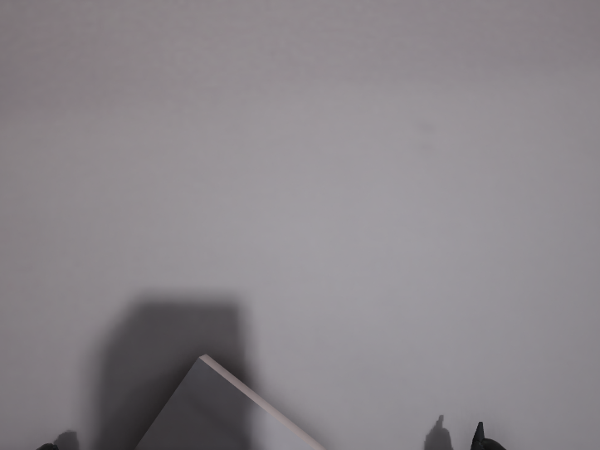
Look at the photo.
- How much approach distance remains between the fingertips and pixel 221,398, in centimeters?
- ~0.9 cm
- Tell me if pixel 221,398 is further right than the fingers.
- No
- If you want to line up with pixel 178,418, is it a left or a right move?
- Left
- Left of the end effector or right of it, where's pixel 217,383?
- Left
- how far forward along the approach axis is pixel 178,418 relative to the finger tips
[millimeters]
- ~6 mm
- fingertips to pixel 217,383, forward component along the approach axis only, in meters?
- ~0.011 m
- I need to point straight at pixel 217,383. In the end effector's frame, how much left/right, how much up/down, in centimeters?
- Left by 1.2 cm, up by 1.1 cm
